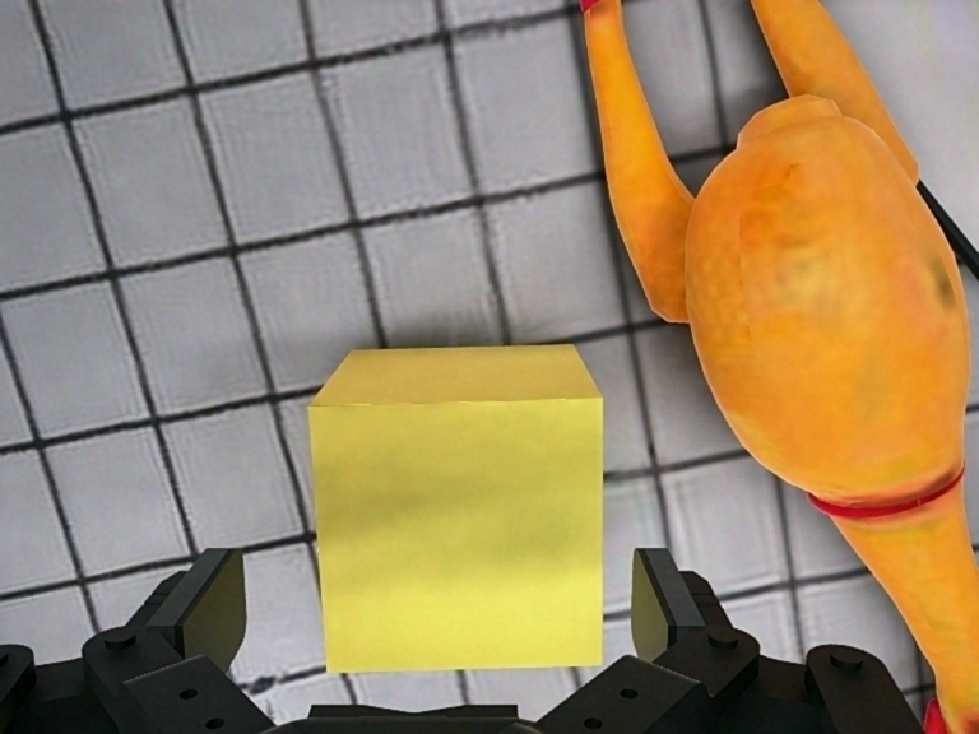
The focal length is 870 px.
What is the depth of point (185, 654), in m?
0.154
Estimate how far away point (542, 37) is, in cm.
25.6
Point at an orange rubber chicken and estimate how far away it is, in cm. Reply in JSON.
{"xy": [855, 424], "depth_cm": 22.1}
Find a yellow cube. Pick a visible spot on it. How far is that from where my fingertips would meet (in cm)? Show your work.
Where the fingertips would meet: pixel (439, 576), depth ≈ 19.7 cm
Yellow cube: pixel (468, 551), depth ≈ 21.5 cm
Forward = object depth - fingertip depth = 21.5 - 19.7 = 1.8 cm
Right of the fingertips ≈ 0.6 cm
Down from the fingertips ≈ -0.2 cm
Straight-line distance = sqrt(forward^2 + right^2 + down^2) = sqrt(1.8^2 + 0.6^2 + (-0.2)^2) = 1.9 cm
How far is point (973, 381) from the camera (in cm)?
28.0
